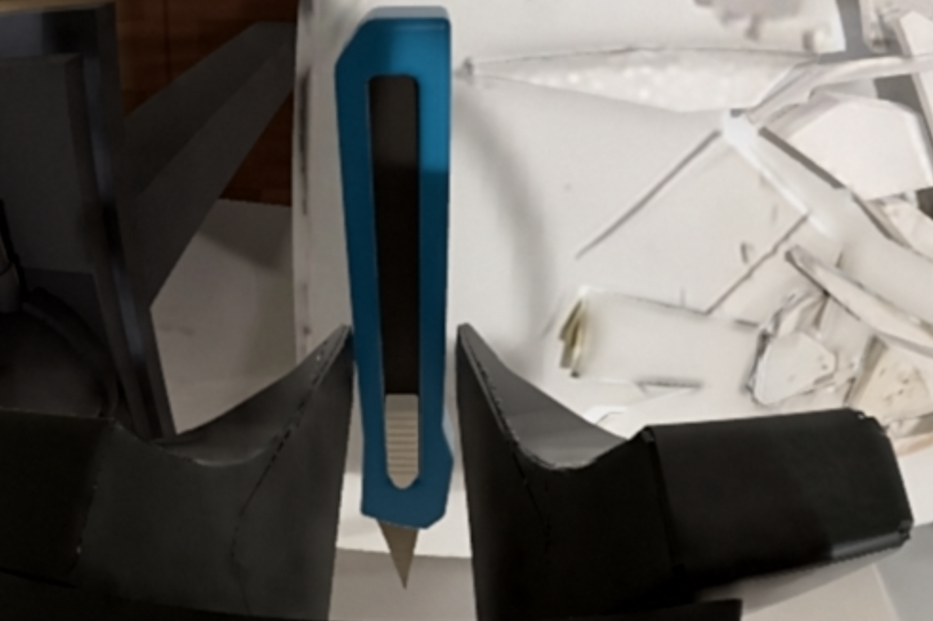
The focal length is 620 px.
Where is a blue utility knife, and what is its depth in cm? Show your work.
Position in the image: (407, 198)
Opposite edges: (350, 298), (448, 297)
Span in pixels = √((448 − 350)² + (298 − 297)²) = 98 px
Actual span ≈ 2.0 cm
Depth = focal length × actual span ÷ span in pixels = 620 × 2.0 ÷ 98 = 12.7 cm
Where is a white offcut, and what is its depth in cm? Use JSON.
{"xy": [859, 147], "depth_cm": 14.3}
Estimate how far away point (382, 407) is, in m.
0.148
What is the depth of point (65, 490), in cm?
3.3
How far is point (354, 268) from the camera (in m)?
0.122
